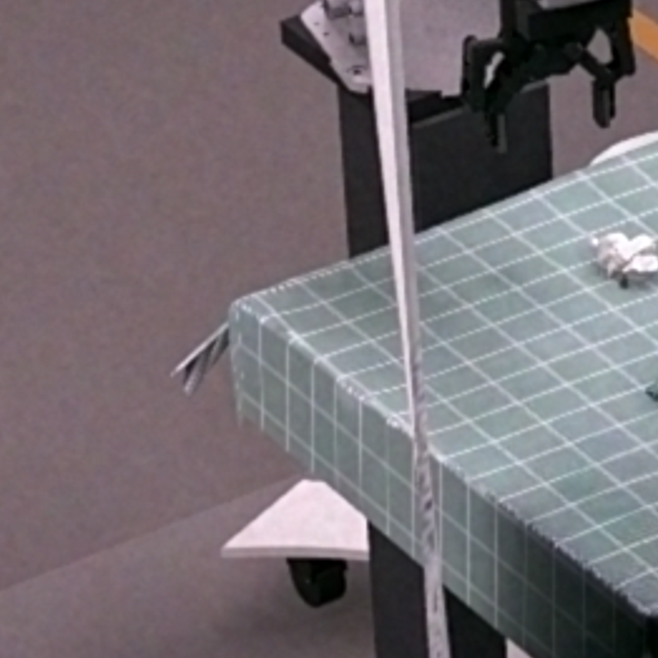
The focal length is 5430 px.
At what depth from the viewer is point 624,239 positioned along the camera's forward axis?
457.1 cm

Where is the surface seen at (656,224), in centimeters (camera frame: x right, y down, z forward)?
(28.0, -8.9, 464.6)

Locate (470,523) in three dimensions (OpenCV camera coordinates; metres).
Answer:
(0.113, 0.155, 4.335)

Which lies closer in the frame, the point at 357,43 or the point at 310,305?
the point at 310,305

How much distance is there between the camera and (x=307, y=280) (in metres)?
4.60

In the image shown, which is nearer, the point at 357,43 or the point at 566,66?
the point at 566,66

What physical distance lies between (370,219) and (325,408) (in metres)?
0.50

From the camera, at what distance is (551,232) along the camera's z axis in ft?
15.24

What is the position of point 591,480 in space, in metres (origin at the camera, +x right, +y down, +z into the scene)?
(0.208, 0.120, 4.307)

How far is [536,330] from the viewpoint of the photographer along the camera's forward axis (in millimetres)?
4510

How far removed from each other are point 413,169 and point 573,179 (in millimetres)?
199

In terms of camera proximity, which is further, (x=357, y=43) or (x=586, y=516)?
(x=357, y=43)

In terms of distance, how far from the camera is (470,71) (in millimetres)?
4423

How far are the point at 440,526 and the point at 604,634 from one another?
0.725ft

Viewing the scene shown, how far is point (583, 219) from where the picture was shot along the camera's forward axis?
4.66 m

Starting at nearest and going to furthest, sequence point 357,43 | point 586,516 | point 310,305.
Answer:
point 586,516 < point 310,305 < point 357,43

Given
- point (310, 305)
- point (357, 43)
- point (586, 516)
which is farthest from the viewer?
point (357, 43)

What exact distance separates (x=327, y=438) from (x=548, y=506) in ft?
0.94

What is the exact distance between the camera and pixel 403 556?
513.1 centimetres

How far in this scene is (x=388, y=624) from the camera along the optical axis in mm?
5211

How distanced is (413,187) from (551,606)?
695 mm

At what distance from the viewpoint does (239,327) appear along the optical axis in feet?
15.02

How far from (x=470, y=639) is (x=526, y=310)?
0.66 metres
